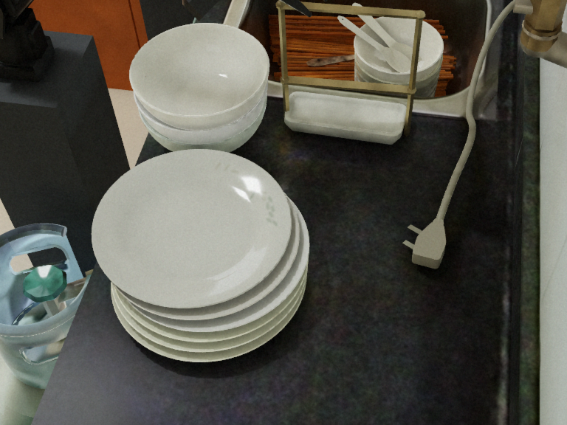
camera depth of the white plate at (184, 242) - 839 millimeters
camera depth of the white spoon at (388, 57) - 1092 millimeters
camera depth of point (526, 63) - 977 millimeters
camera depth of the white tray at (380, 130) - 968 millimeters
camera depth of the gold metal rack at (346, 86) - 939 millimeters
